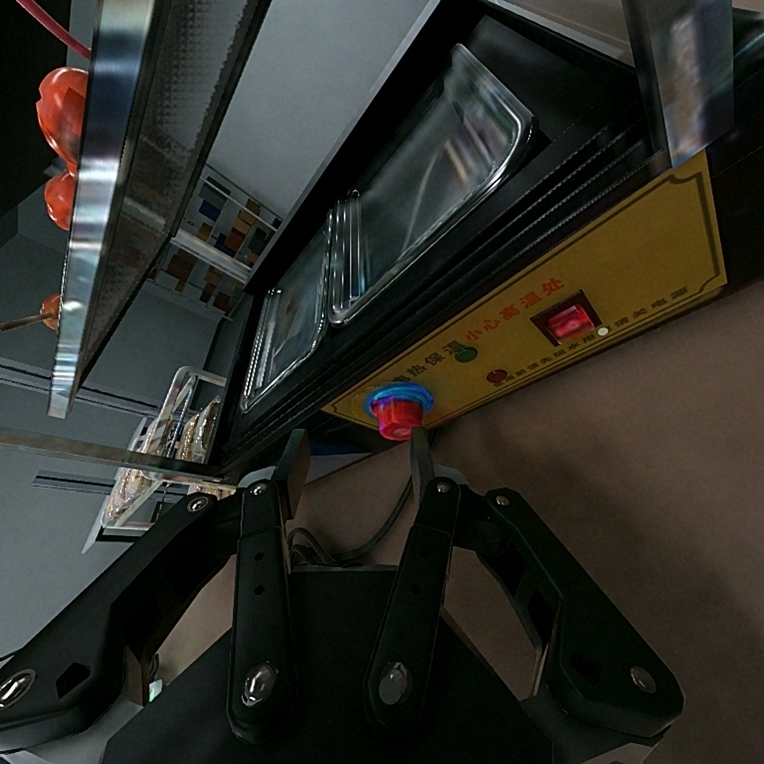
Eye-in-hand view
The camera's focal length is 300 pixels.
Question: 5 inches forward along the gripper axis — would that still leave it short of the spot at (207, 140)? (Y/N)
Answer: Y

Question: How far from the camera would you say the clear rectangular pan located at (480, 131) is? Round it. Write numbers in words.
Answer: eight inches

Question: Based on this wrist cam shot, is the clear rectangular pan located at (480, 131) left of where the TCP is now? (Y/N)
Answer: N

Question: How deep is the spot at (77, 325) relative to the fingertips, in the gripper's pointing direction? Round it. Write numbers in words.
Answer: two inches

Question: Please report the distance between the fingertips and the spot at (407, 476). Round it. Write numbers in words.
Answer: six inches

